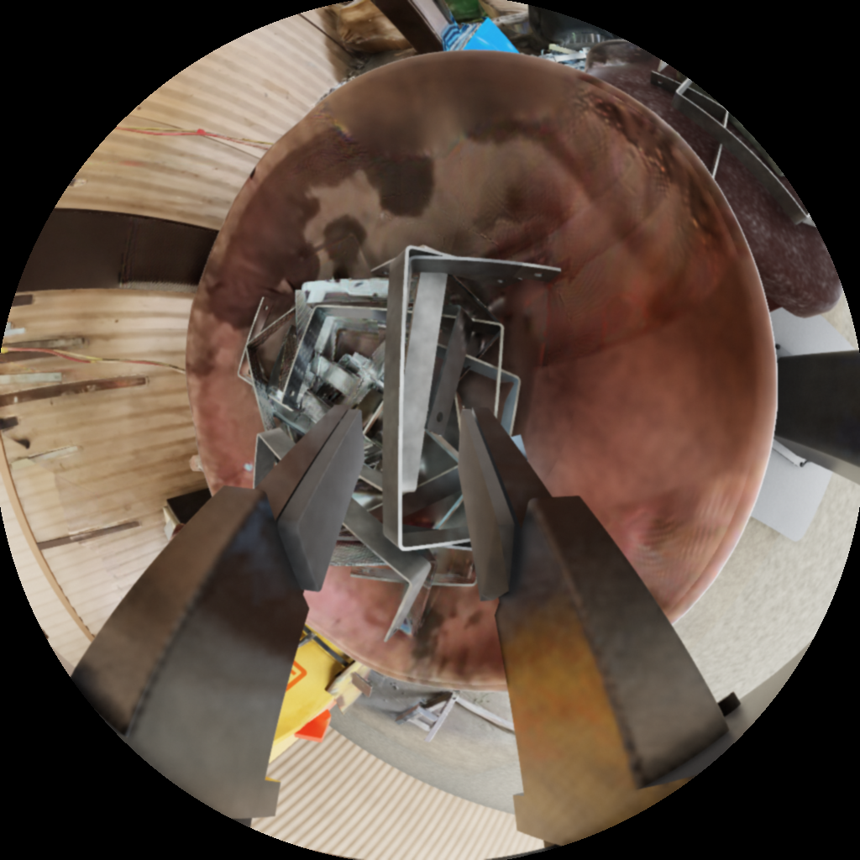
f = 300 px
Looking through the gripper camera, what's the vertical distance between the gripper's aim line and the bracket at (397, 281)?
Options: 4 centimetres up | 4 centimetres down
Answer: 4 centimetres up
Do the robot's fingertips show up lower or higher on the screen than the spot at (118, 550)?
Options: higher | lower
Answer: higher
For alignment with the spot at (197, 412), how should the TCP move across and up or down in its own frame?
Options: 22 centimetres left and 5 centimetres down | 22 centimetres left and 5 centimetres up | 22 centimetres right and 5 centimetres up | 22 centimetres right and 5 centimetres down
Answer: 22 centimetres left and 5 centimetres down
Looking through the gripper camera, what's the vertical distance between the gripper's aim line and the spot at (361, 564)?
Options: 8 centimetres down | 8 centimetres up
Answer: 8 centimetres down
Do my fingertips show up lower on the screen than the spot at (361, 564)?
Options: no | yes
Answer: no
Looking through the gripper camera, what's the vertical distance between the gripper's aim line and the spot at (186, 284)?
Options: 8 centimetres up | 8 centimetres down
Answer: 8 centimetres up
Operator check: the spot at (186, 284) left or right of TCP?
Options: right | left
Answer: left
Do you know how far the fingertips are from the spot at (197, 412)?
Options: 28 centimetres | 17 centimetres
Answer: 28 centimetres
